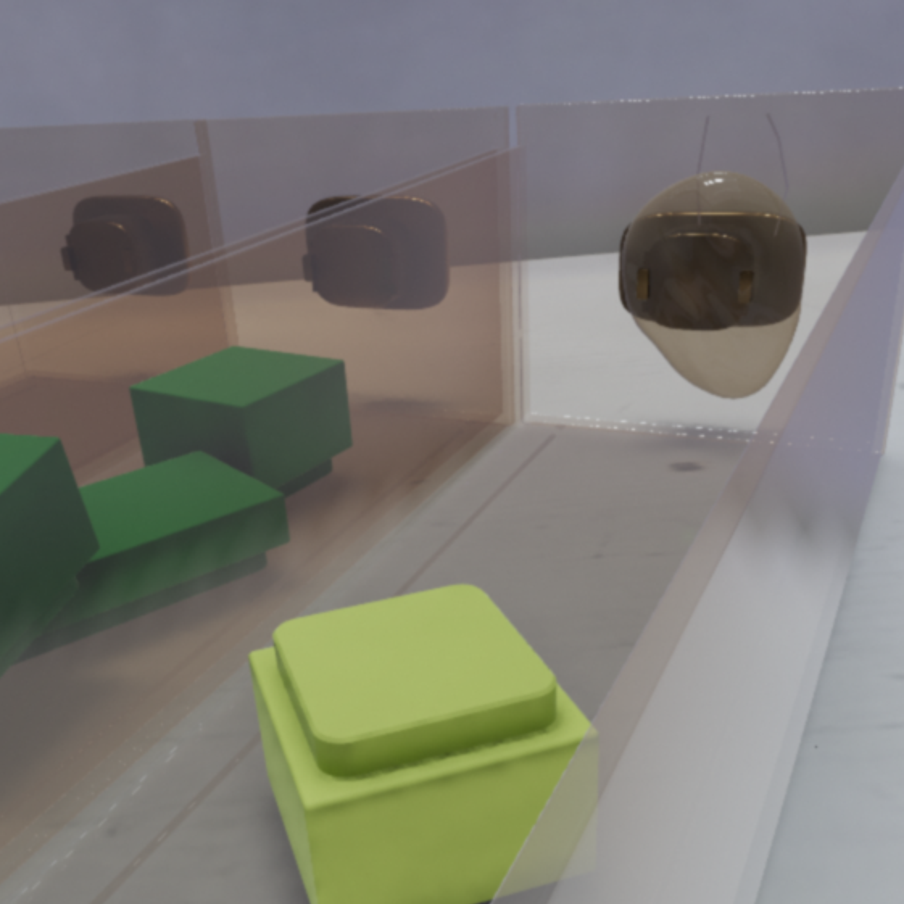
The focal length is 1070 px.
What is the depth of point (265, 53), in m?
0.398
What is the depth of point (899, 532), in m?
0.193
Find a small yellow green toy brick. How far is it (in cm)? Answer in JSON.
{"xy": [373, 809], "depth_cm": 10.7}
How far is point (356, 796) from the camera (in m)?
0.106
